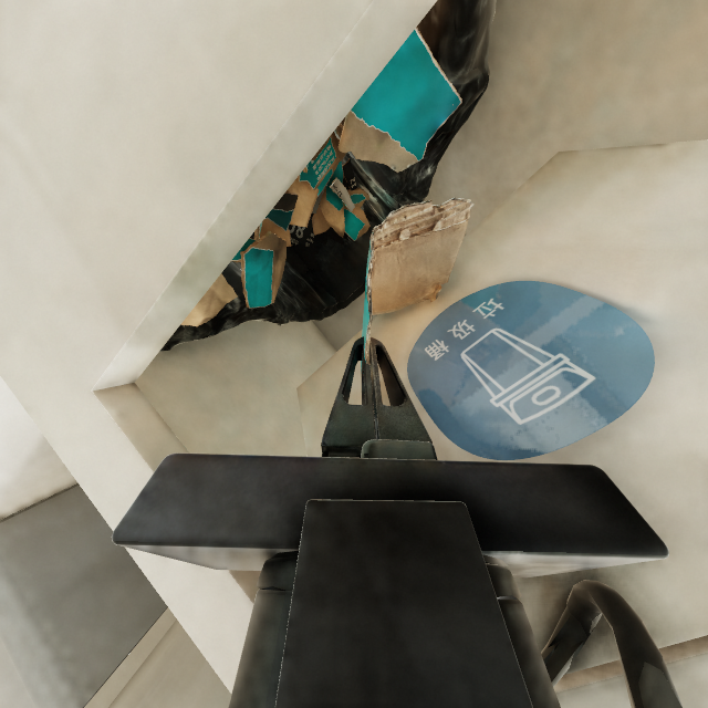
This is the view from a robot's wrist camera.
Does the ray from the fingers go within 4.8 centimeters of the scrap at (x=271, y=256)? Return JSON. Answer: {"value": false}
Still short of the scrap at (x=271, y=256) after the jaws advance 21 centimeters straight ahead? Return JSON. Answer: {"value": false}
